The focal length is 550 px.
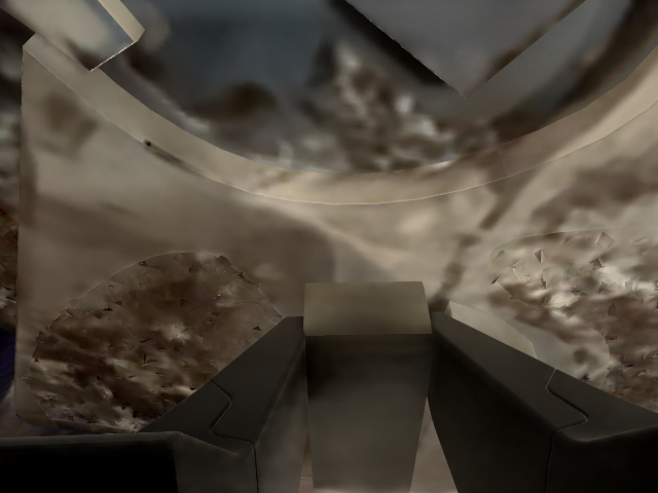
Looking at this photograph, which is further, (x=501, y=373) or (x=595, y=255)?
(x=595, y=255)

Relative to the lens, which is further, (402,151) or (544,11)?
(402,151)

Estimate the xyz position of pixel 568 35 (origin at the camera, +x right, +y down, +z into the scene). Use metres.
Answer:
(0.045, -0.040, 0.103)

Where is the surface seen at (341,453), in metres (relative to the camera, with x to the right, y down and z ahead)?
(0.003, 0.045, 0.118)

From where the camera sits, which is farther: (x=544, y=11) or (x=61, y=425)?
(x=61, y=425)

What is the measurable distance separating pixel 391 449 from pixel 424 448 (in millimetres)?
36

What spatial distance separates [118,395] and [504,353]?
4.70 inches

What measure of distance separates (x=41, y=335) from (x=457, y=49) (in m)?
0.12

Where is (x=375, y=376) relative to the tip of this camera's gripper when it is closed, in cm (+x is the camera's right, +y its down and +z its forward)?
(0.3, 0.5, -1.1)

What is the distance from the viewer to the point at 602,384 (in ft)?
0.53

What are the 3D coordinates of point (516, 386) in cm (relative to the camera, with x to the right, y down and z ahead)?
(2.4, 1.8, 7.1)

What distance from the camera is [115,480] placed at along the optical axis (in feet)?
0.12

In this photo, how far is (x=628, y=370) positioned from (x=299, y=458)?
0.11 metres

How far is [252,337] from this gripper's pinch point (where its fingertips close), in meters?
0.04

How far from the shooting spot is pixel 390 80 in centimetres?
11.0

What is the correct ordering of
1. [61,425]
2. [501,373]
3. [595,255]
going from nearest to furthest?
[501,373] < [595,255] < [61,425]

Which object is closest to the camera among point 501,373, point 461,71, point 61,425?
point 501,373

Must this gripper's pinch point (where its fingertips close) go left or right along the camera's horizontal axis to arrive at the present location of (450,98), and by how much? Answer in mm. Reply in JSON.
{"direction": "right", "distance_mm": 20}

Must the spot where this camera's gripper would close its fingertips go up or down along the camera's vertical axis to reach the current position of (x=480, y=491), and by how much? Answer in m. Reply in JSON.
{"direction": "down", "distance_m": 0.017}

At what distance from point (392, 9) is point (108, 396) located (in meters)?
0.13

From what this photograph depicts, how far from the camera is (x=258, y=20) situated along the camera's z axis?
102mm

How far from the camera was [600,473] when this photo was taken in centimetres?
5.2

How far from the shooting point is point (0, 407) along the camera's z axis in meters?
0.18

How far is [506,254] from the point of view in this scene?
0.12 meters

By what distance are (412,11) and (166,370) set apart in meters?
0.11

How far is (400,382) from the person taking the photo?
10.2 centimetres

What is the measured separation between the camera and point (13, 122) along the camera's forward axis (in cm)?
11.7
